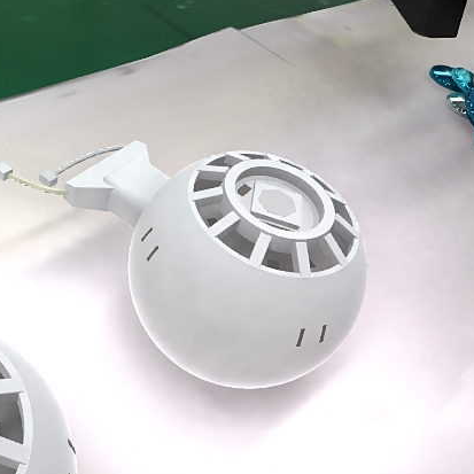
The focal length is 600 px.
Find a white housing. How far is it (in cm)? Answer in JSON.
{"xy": [231, 237], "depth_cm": 15.9}
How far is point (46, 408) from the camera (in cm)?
10.5
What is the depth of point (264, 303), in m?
0.14
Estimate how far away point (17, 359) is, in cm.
10.8
